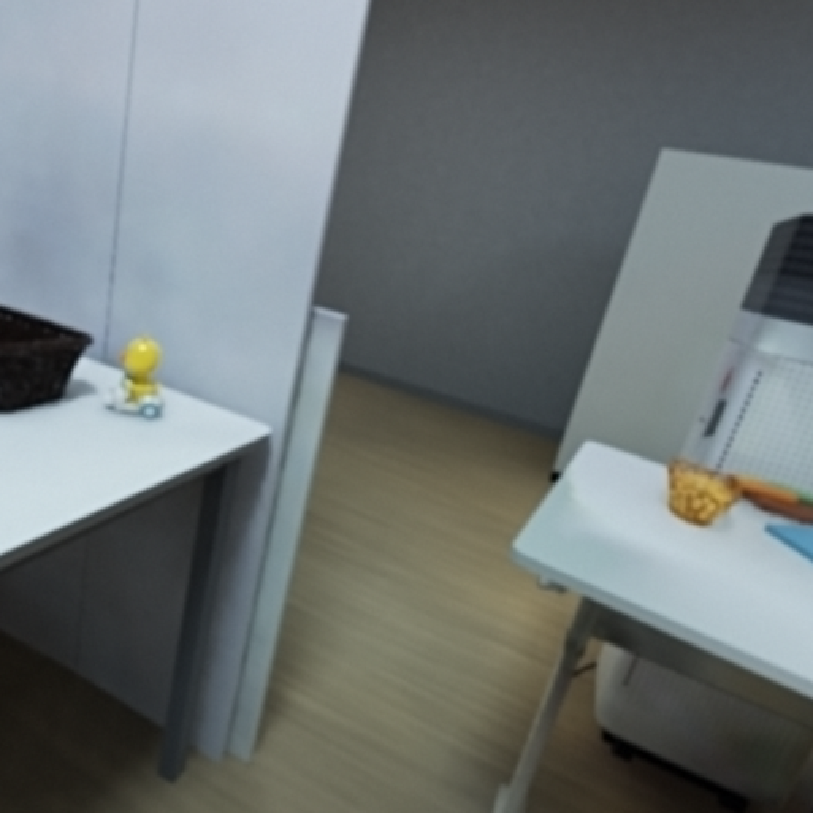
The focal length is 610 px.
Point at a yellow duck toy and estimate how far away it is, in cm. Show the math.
Position in the image: (145, 363)
Edge pixels: (131, 411), (148, 340)
Size in pixels = sqrt((148 - 131)^2 + (411 - 340)^2) = 73 px
Real size ≈ 11.5 cm
Distance from the camera = focal length * real size / size in pixels = 610 * 11.5 / 73 = 96.1 cm
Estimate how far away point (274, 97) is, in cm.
91.9
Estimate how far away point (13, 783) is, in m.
1.113
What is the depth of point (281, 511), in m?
1.104
